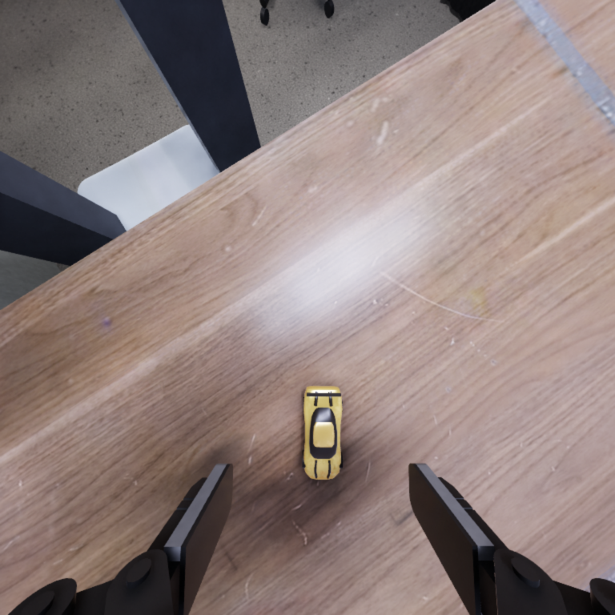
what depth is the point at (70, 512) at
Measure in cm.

I'd estimate 15.8 cm.

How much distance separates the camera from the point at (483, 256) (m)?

0.173 m.

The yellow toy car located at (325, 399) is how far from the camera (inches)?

It's about 5.9 in away.

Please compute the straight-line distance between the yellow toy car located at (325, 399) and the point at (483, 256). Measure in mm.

Around 183 mm, point to point.

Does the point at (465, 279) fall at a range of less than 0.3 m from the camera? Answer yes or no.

yes

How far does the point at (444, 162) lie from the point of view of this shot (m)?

0.178 m from the camera.

